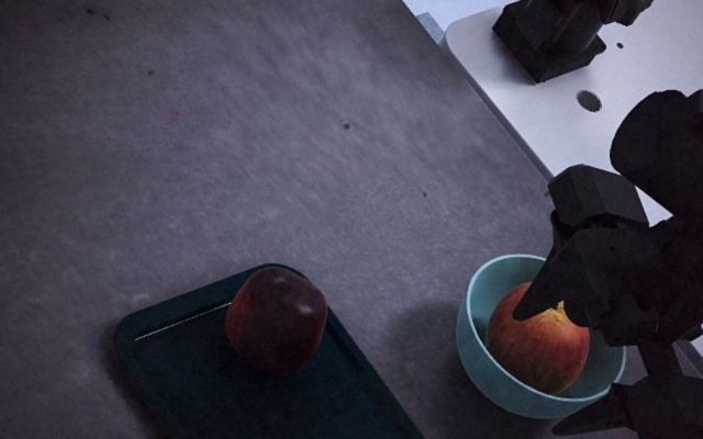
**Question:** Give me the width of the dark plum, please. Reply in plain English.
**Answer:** About 0.2 feet.

